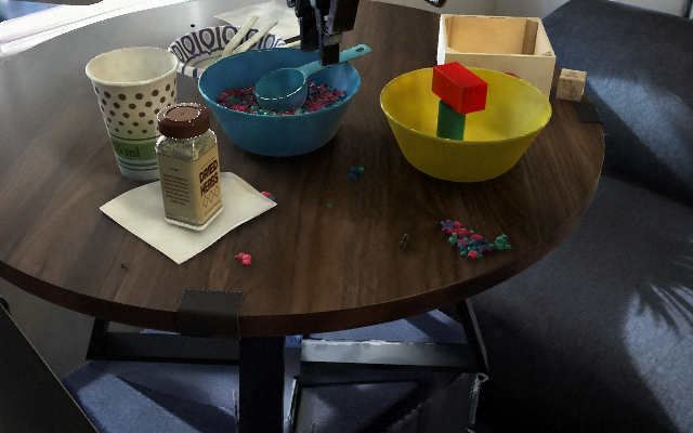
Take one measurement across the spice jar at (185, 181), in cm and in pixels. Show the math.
True size ≈ 5.3 cm
Edge pixels: (160, 184), (219, 178)
Apparent size = sqrt((219 - 160)^2 + (184 - 178)^2) = 59 px
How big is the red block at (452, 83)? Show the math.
True size ≈ 6.7 cm
Edge pixels: (433, 70), (484, 106)
Apparent size = sqrt((484 - 433)^2 + (106 - 70)^2) = 62 px
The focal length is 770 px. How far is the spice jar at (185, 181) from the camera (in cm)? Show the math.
Distance = focal length * true size / apparent size = 770 * 5.3 / 59 = 69.2 cm
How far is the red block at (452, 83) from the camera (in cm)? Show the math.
Distance = focal length * true size / apparent size = 770 * 6.7 / 62 = 83.2 cm
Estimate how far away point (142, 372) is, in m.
1.15
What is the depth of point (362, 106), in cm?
92.7
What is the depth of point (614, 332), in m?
1.52
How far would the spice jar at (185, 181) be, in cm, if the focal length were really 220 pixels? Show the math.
Distance = focal length * true size / apparent size = 220 * 5.3 / 59 = 19.8 cm
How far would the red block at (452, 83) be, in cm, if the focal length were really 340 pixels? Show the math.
Distance = focal length * true size / apparent size = 340 * 6.7 / 62 = 36.7 cm
